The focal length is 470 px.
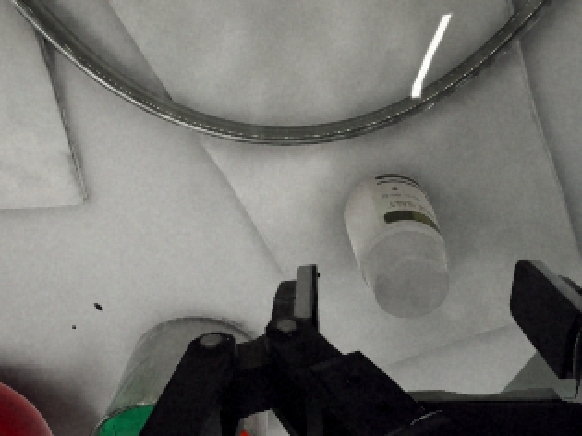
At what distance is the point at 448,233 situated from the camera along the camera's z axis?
24.0 cm

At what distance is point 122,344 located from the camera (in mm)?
292

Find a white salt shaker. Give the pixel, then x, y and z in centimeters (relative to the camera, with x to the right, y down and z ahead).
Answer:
(398,200), at (4.6, -0.6, 20.1)

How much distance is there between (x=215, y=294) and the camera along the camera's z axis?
0.272 meters

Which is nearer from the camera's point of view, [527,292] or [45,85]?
[527,292]

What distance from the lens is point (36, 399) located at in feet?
1.043

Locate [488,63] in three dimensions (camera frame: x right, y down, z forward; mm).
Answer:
(80, -61, 191)

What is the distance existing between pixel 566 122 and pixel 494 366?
0.157 meters

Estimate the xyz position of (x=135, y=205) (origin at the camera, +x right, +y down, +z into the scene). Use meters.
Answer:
(-0.080, -0.005, 0.247)

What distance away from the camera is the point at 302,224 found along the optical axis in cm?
24.0

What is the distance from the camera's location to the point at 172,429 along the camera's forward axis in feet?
0.275

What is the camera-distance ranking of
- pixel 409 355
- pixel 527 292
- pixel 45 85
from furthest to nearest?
pixel 409 355 → pixel 45 85 → pixel 527 292

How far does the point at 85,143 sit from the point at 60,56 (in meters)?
0.039

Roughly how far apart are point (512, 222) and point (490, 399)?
16.6 cm

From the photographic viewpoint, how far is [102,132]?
9.05 inches

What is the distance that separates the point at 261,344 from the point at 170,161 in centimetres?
14.2

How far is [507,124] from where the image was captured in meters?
0.214

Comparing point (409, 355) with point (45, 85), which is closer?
point (45, 85)
